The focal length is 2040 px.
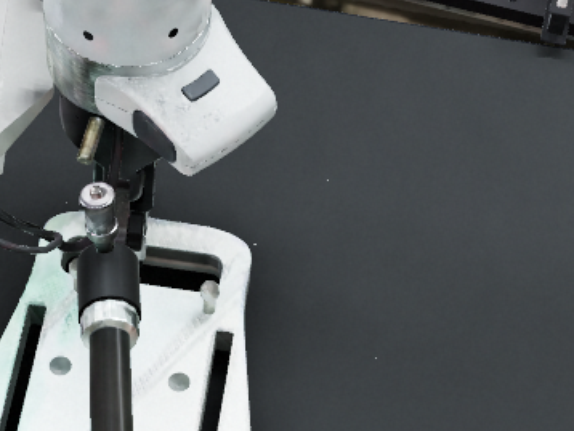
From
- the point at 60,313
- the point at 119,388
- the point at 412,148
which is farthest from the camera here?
the point at 412,148

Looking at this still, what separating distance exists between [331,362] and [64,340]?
6.38 inches

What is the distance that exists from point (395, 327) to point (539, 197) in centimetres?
14.5

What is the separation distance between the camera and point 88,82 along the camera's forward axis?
1064 mm

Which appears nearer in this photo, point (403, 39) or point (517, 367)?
point (517, 367)

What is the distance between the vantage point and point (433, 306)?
50.00 inches

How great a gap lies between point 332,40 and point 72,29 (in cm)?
38.2

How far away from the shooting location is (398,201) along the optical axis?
131.7 cm

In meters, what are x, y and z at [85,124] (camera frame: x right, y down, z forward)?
(-0.109, -0.050, 1.111)

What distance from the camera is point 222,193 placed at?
130.9cm

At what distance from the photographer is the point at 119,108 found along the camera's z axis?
1065 millimetres

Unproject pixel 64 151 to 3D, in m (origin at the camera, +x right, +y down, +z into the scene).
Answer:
(-0.143, -0.041, 1.319)

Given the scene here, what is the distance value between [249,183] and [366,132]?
9.1 cm

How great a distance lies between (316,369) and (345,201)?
0.130 m

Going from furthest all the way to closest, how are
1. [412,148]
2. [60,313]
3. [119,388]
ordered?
[412,148] > [60,313] > [119,388]

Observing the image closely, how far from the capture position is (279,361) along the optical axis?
4.058ft

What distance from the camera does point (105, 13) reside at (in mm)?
1015

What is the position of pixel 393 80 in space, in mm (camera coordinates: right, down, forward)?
(72, -91, 1378)

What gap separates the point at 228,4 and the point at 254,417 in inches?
13.01

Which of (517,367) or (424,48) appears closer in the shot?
(517,367)

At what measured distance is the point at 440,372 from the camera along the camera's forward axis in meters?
1.241

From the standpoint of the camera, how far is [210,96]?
106.1 cm

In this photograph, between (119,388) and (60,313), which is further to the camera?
(60,313)
